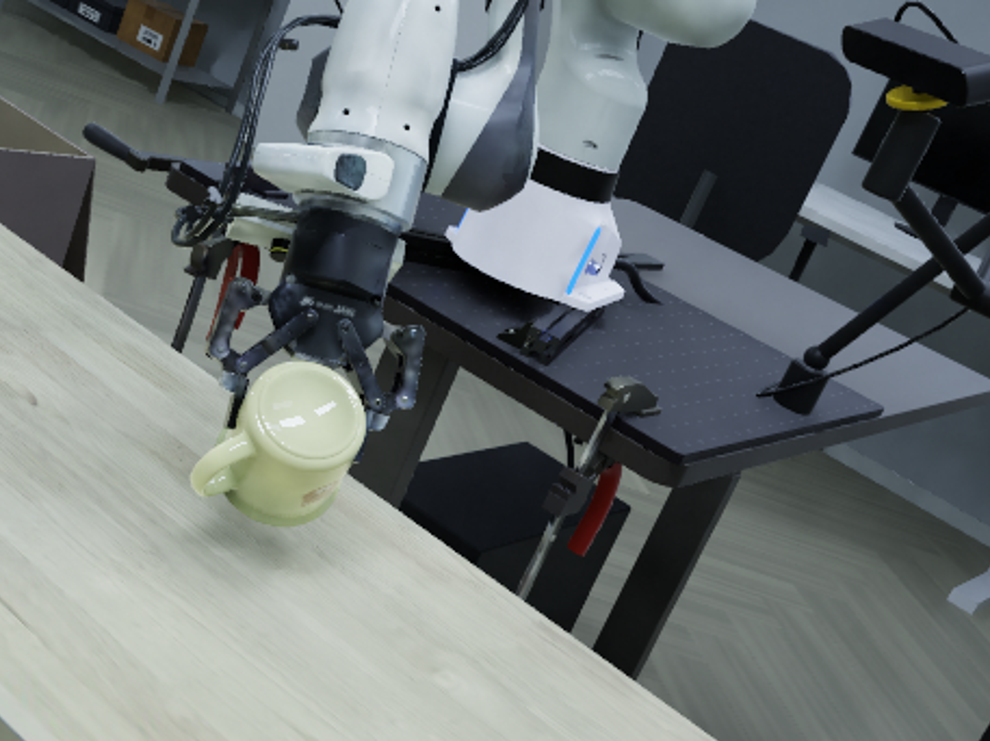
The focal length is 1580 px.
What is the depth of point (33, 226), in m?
2.746
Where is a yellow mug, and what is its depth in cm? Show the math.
Position in the image: (295, 412)
Edge pixels: (243, 513), (340, 377)
Size in pixels = √((340 − 243)² + (513 − 377)²) = 167 px
Actual size ≈ 12.0 cm
Distance = focal length × actual size / size in pixels = 1580 × 12.0 / 167 = 113.5 cm
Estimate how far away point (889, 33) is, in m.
1.213
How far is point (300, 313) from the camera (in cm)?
109.9
